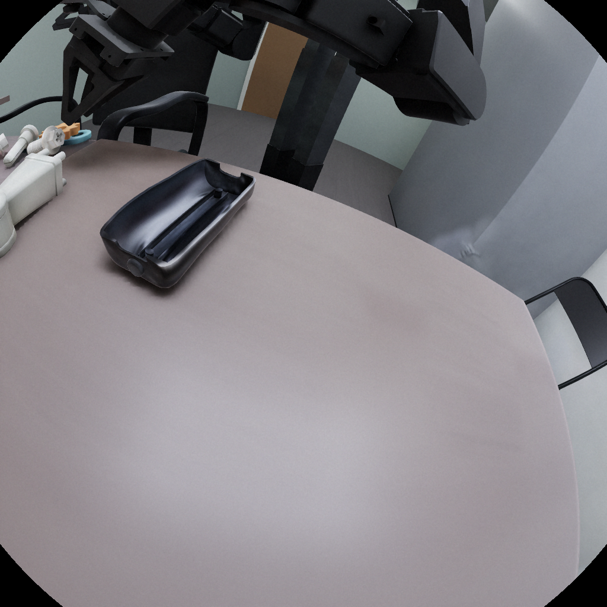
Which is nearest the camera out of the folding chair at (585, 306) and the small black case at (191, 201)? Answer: I'd say the small black case.
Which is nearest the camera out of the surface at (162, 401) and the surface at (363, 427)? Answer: I'd say the surface at (162, 401).
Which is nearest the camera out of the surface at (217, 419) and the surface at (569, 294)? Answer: I'd say the surface at (217, 419).
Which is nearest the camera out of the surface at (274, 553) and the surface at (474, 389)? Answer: I'd say the surface at (274, 553).
